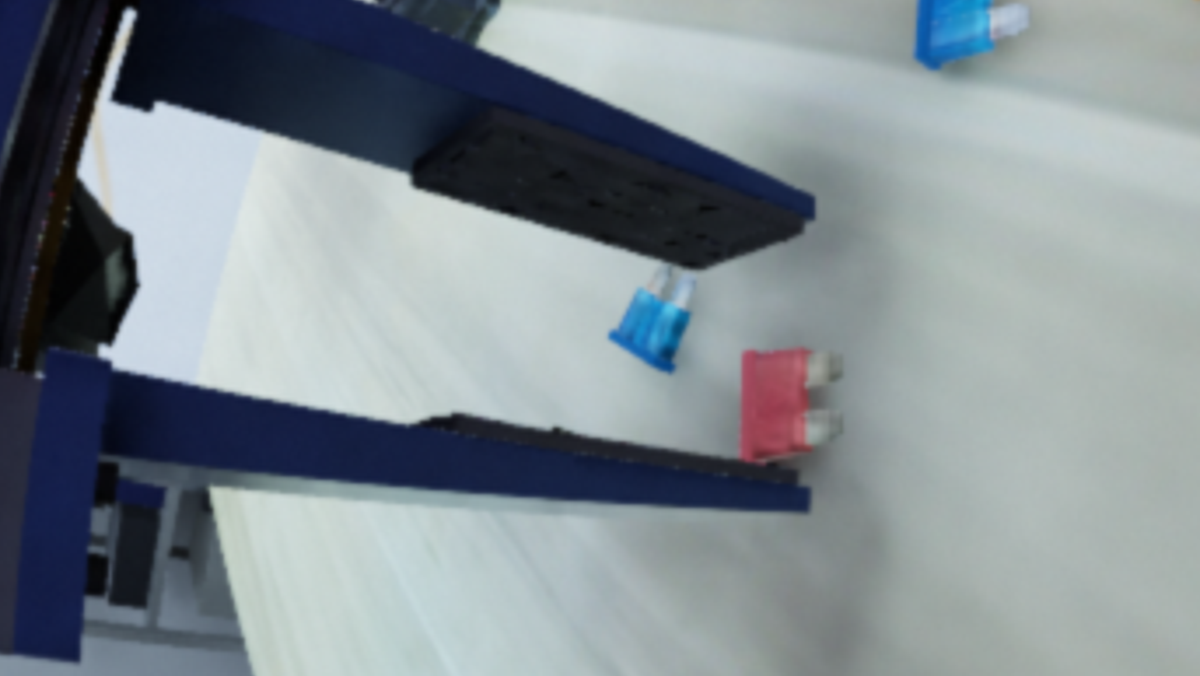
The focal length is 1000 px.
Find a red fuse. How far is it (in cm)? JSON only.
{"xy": [767, 404], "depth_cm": 16.2}
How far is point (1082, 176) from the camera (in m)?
0.128
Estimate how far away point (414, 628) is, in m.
0.262
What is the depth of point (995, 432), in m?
0.131
